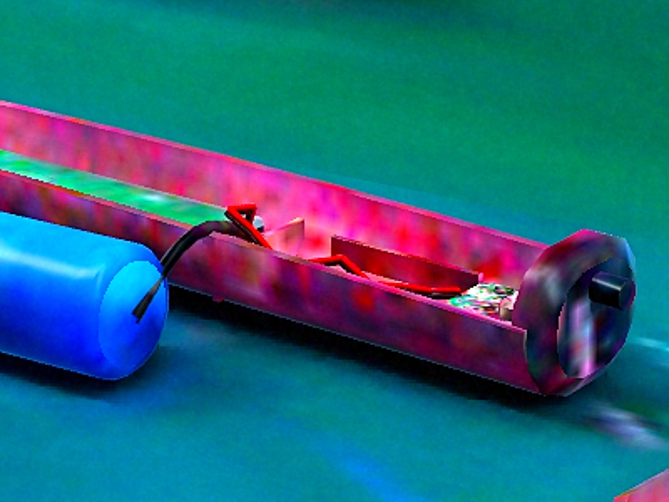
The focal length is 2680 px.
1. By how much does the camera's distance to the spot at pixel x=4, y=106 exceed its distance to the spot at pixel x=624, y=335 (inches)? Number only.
3.6
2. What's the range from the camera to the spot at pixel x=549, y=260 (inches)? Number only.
17.9
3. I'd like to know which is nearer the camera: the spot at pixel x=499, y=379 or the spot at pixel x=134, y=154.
spot at pixel x=499, y=379
